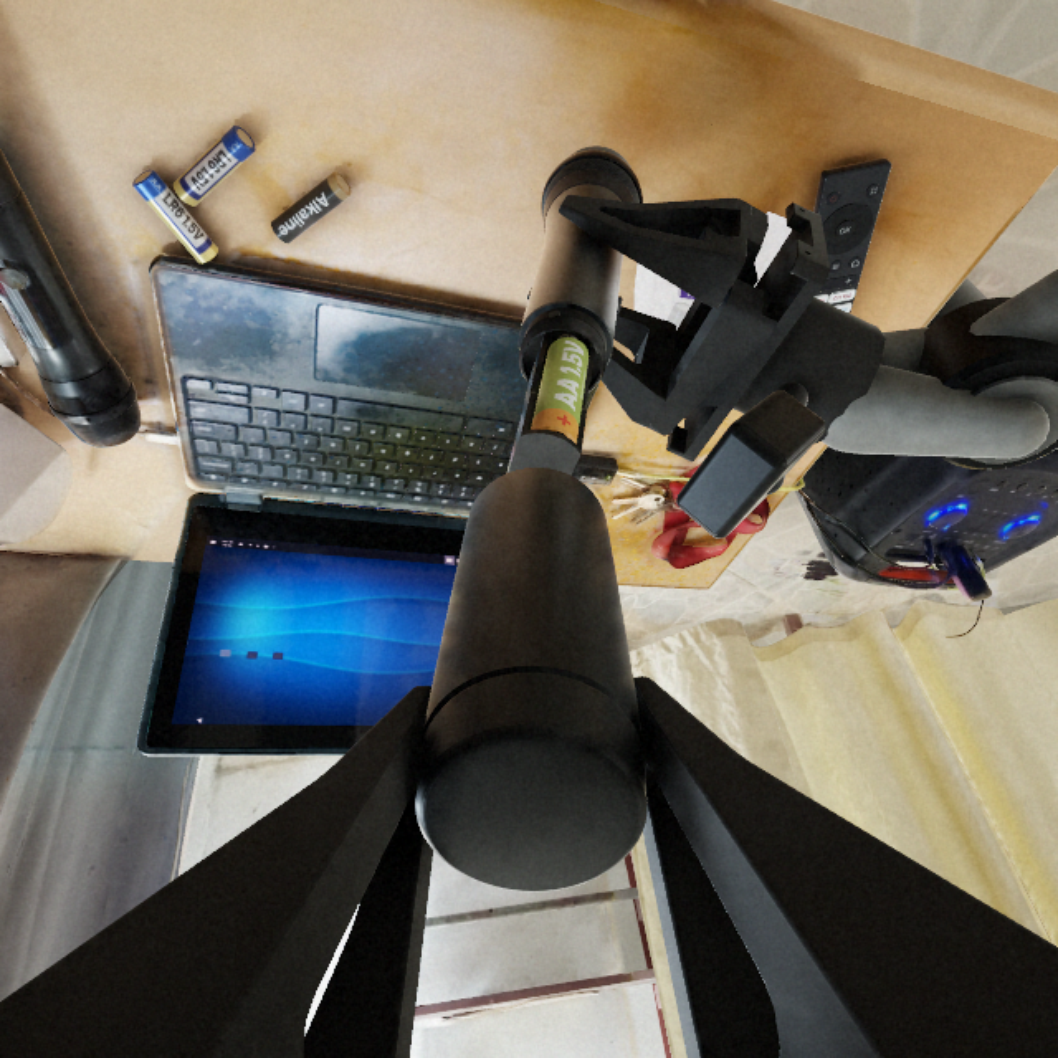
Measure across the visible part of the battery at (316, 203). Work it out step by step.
Actual span ≈ 5.2 cm
Opposite edges: (276, 236), (346, 180)
Span in pixels = √((346 - 276)² + (236 - 180)²) = 90 px
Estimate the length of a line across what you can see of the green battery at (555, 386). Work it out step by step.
Actual span ≈ 1.4 cm
Opposite edges: (540, 383), (583, 392)
Span in pixels = √((583 - 540)² + (392 - 383)²) = 44 px
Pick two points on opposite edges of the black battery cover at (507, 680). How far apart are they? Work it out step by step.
Actual span ≈ 3.1 cm
Opposite edges: (433, 680), (633, 680)
Span in pixels = 633 - 433 = 200 px
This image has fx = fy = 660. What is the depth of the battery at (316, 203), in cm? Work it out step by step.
Depth = focal length × actual span / span in pixels = 660 × 5.2 / 90 = 38.1 cm
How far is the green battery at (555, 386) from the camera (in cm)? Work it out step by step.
Depth = focal length × actual span / span in pixels = 660 × 1.4 / 44 = 21.0 cm
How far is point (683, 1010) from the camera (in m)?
0.087
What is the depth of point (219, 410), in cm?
47.5
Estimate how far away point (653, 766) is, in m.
0.094
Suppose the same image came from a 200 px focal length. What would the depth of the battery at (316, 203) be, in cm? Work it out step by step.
Depth = focal length × actual span / span in pixels = 200 × 5.2 / 90 = 11.6 cm
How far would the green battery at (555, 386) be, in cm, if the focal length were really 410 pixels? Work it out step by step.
Depth = focal length × actual span / span in pixels = 410 × 1.4 / 44 = 13.0 cm
